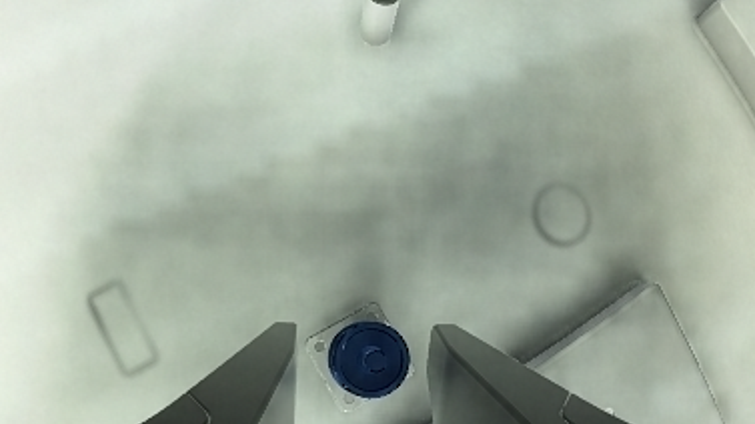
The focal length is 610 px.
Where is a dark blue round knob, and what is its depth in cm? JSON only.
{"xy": [379, 359], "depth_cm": 9.4}
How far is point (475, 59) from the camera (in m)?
0.139
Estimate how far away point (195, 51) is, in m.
0.140
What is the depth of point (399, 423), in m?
0.123
